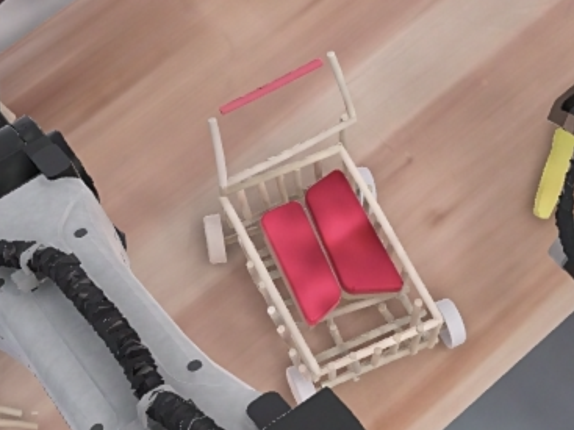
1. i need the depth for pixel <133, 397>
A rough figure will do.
41 cm
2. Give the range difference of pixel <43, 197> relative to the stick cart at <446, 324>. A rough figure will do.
-33 cm
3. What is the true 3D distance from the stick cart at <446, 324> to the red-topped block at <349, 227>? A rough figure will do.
10 cm
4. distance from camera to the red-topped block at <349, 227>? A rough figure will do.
79 cm
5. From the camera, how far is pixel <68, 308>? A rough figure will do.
45 cm
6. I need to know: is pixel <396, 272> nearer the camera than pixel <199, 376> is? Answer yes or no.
no
